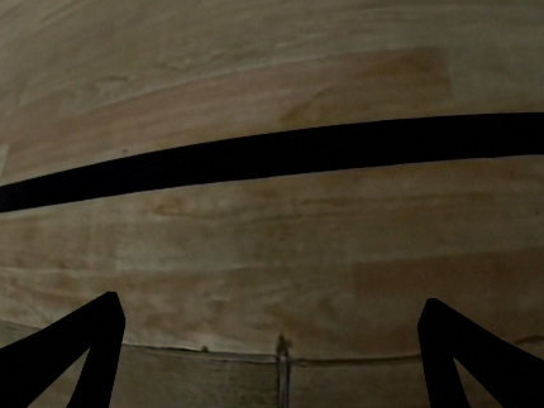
What's the range from the camera to the spot at (276, 365)?
=> 22.1 cm
How far away from the viewer does the spot at (457, 27) sit?
=> 27.3 cm
Judging by depth only, is the spot at (0, 205) nearer to the viewer than the spot at (320, 85)? Yes or no?
=> no
So which is further, the spot at (444, 313) or the spot at (75, 113)?
=> the spot at (75, 113)
How much distance separates the camera from the spot at (229, 292)?
=> 24.8 cm
Using depth, how far is the spot at (276, 365) from the spot at (320, 85)?
=> 22.2 cm
